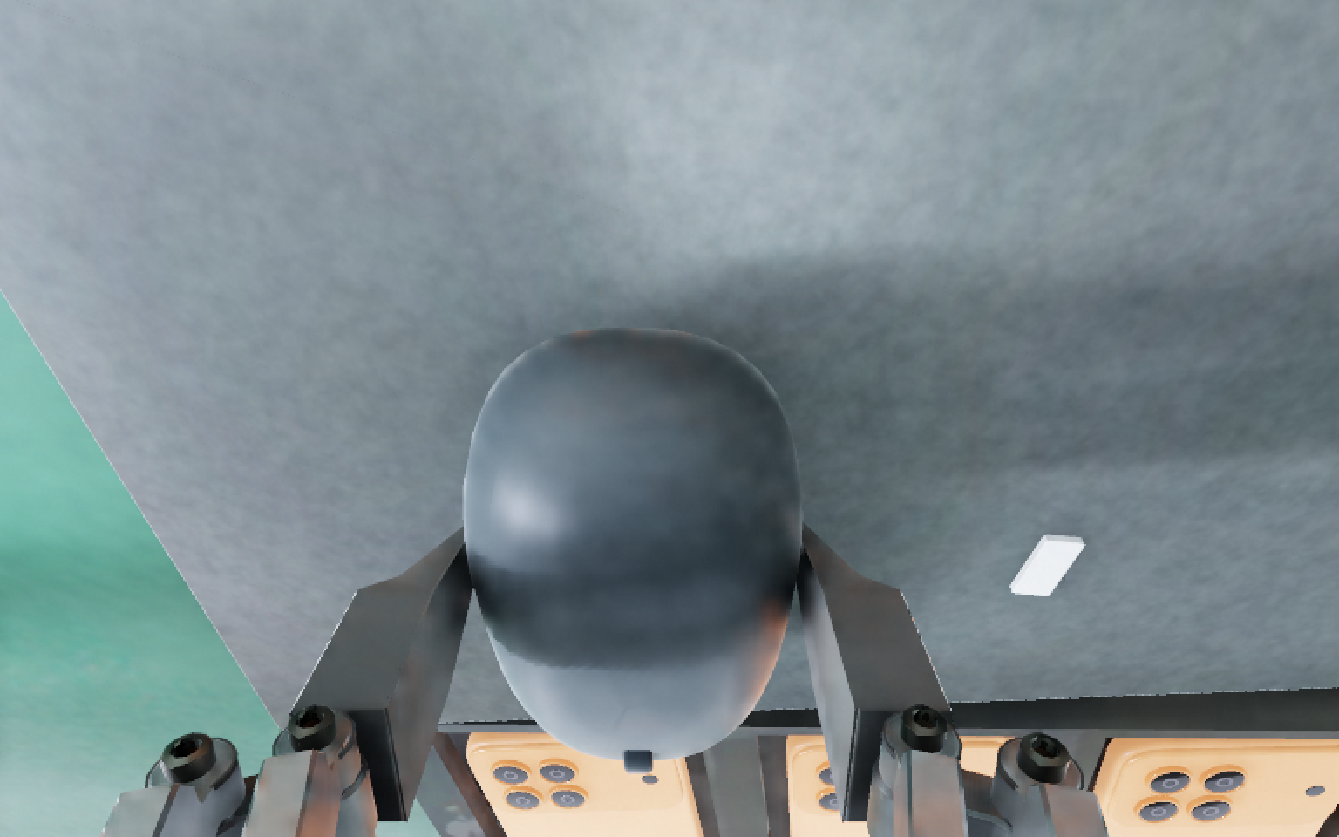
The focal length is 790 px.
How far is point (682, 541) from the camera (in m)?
0.116
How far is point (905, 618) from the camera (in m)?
0.119
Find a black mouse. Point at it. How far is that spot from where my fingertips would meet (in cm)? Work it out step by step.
Where the fingertips would meet: pixel (638, 533), depth ≈ 16.3 cm
Black mouse: pixel (612, 564), depth ≈ 11.8 cm
Ahead = object depth − fingertip depth = 11.8 − 16.3 = -4.5 cm
Right of the fingertips ≈ -0.2 cm
Down from the fingertips ≈ -0.2 cm
Distance = √(ahead² + right² + down²) = √((-4.5)² + (-0.2)² + (-0.2)²) = 4.5 cm
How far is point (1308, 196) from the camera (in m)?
0.142
